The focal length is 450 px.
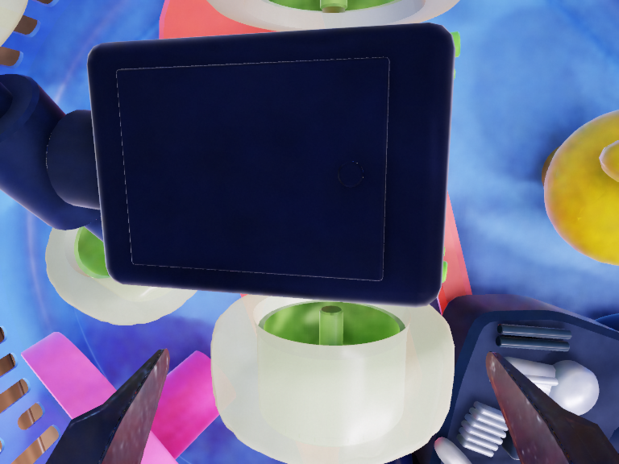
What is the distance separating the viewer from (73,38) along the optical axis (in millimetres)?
212

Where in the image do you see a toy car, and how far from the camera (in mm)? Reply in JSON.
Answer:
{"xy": [139, 198], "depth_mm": 122}

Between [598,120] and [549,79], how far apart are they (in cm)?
4.7

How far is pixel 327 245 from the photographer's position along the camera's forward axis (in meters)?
0.11

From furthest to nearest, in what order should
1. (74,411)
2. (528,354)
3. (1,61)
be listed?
1. (1,61)
2. (528,354)
3. (74,411)

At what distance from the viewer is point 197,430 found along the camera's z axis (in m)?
0.22

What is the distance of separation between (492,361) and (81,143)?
0.452 feet

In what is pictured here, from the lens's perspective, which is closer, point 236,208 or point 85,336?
point 236,208

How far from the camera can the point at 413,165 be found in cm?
10.5

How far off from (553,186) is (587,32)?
0.08 metres

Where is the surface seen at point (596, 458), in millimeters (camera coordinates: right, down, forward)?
(61, 49, 96)

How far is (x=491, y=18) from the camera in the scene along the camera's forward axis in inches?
7.68

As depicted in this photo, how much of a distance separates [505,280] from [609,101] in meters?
0.09

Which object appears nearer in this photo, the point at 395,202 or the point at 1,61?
the point at 395,202

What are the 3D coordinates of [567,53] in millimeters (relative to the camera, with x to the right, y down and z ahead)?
(114, -79, 196)

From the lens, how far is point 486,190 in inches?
8.49

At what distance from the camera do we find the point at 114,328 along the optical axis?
0.26 meters

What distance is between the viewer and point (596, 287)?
0.733 feet
